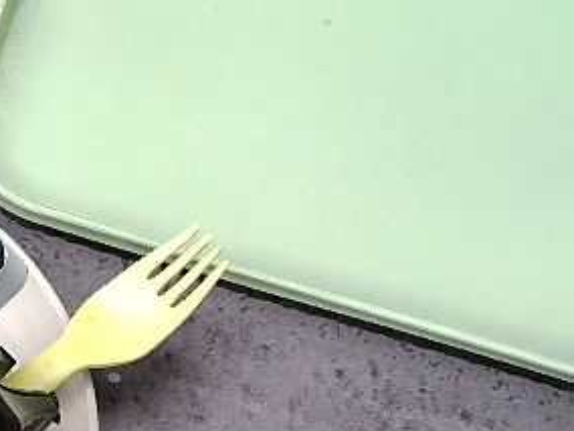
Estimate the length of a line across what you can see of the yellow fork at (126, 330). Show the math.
True size ≈ 2.5 cm
Endpoints: (94, 293), (145, 353)
Size in the image = √((145 - 94)² + (353 - 293)²) = 79 px
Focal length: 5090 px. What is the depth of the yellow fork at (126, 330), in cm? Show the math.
Depth = focal length · true size / size in the image = 5090 · 2.5 / 79 = 161.1 cm
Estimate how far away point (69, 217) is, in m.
1.607
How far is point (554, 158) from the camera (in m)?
1.653
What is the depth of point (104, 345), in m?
1.546
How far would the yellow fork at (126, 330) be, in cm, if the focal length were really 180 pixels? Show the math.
Depth = focal length · true size / size in the image = 180 · 2.5 / 79 = 5.7 cm
